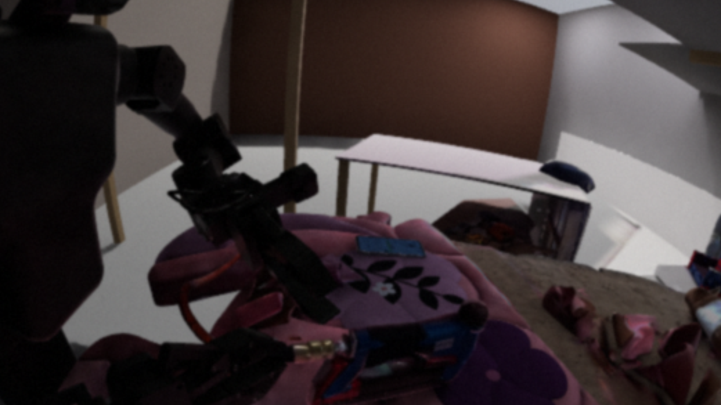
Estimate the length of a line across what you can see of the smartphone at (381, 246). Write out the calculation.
True size ~ 16.7 cm
Endpoints: (355, 244), (424, 250)
Apparent size = sqrt((424 - 355)**2 + (250 - 244)**2) = 69 px
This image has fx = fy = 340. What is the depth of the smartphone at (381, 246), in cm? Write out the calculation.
Depth = focal length * true size / apparent size = 340 * 16.7 / 69 = 82.3 cm
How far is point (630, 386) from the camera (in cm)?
55.6
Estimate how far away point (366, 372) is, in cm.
39.2
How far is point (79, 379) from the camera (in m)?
0.391
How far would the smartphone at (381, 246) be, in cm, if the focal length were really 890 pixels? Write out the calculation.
Depth = focal length * true size / apparent size = 890 * 16.7 / 69 = 215.4 cm
